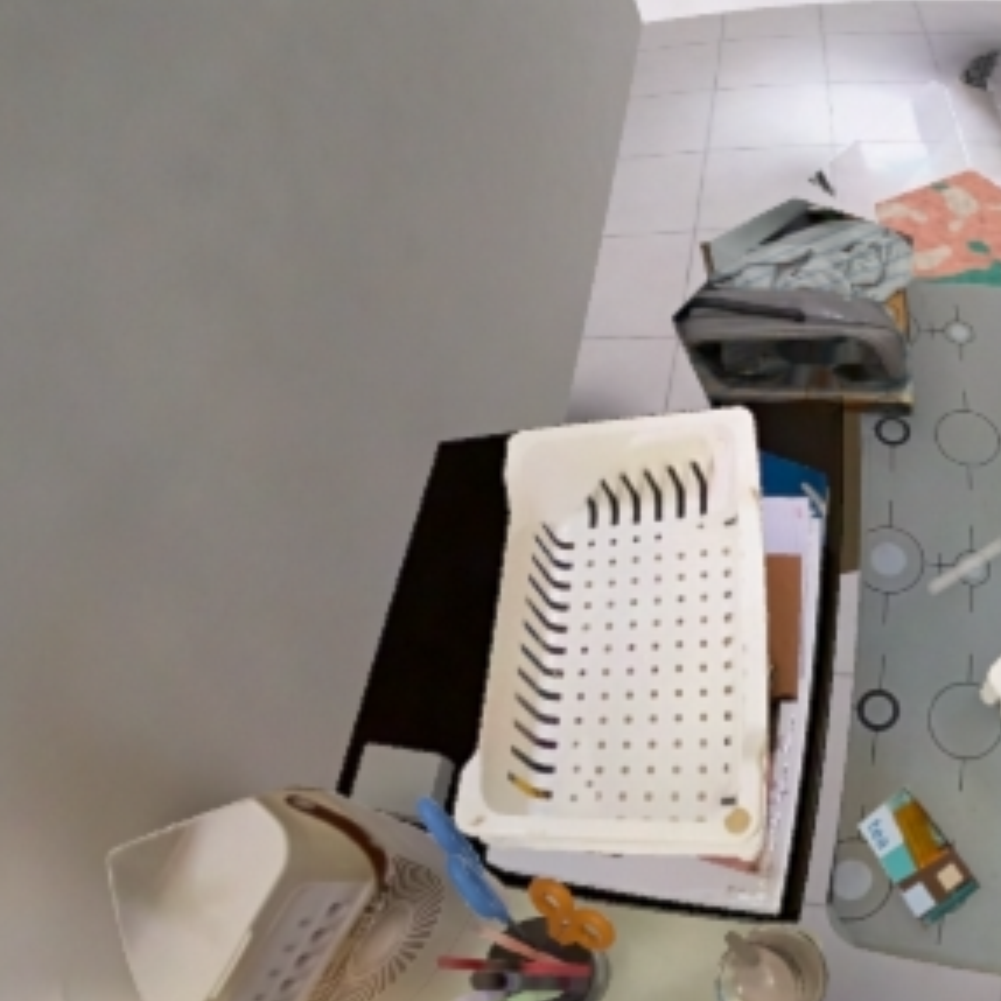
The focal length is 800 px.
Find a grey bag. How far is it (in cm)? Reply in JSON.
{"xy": [831, 323], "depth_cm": 78.7}
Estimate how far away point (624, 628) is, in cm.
58.6
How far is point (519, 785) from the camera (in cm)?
53.1
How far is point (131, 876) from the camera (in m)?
0.515
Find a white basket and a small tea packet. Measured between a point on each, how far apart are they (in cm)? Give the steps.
White basket: pixel (614, 729), depth ≈ 55.1 cm
Small tea packet: pixel (915, 848), depth ≈ 54.1 cm
Offset across the image ≈ 27.4 cm
Depth offset = 55.1 - 54.1 = 1.0 cm
Total distance = sqrt(offset across the image^2 + depth offset^2) = sqrt(27.4^2 + 1.0^2) = 27.4 cm
